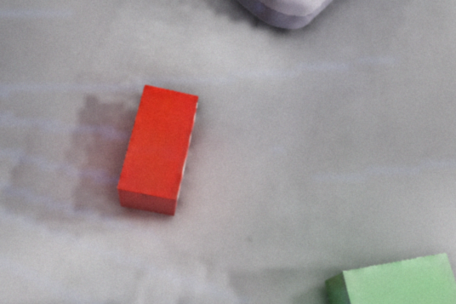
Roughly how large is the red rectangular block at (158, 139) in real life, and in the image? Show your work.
Actual size ~ 6.4 cm
Opposite edges: (144, 210), (169, 90)
Size in pixels = sqrt((169 - 144)**2 + (210 - 90)**2) = 123 px
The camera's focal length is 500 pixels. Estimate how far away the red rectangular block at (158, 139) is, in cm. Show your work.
Distance = focal length * actual size / size in pixels = 500 * 6.4 / 123 = 26.0 cm
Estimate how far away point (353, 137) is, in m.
0.311
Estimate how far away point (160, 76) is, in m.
0.301
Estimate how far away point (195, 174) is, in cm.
28.2
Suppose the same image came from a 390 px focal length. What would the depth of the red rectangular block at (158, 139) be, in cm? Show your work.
Distance = focal length * actual size / size in pixels = 390 * 6.4 / 123 = 20.3 cm
